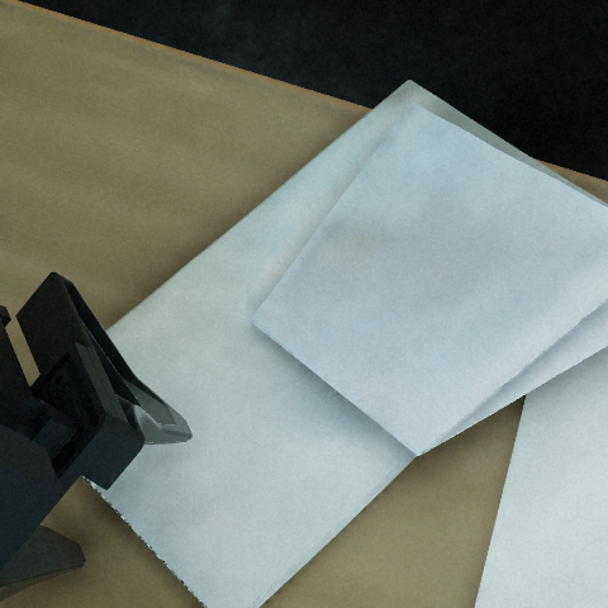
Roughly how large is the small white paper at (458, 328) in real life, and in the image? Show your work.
True size ≈ 10.8 cm
Endpoints: (383, 428), (566, 185)
Apparent size = √((566 − 383)² + (428 − 185)²) = 304 px
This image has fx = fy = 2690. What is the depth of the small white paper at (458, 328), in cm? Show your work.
Depth = focal length × true size ÷ apparent size = 2690 × 10.8 ÷ 304 = 95.6 cm
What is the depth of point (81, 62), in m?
1.036
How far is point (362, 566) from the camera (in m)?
0.955
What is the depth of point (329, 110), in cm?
102.6
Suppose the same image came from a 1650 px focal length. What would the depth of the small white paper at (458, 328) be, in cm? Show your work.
Depth = focal length × true size ÷ apparent size = 1650 × 10.8 ÷ 304 = 58.6 cm
